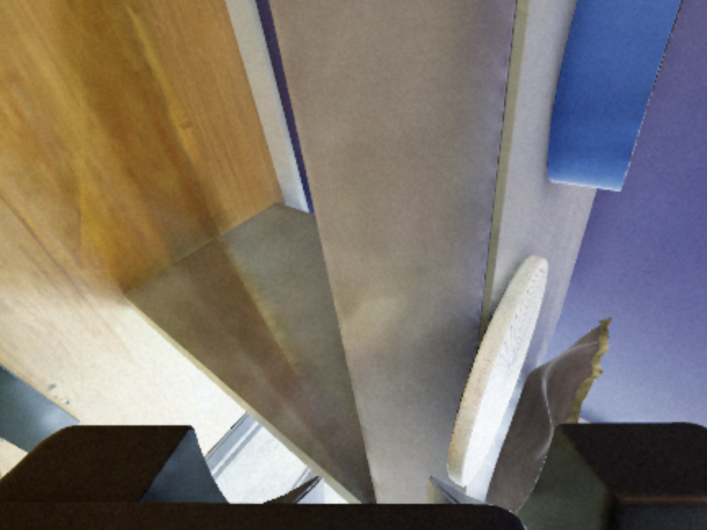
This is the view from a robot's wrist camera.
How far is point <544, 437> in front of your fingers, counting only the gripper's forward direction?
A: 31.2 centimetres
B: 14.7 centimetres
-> B: 14.7 centimetres
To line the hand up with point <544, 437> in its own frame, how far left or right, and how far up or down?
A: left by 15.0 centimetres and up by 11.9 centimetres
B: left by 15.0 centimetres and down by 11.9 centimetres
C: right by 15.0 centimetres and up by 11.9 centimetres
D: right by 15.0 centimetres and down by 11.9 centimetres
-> D: right by 15.0 centimetres and down by 11.9 centimetres
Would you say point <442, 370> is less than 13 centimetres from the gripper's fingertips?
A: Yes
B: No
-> A: Yes
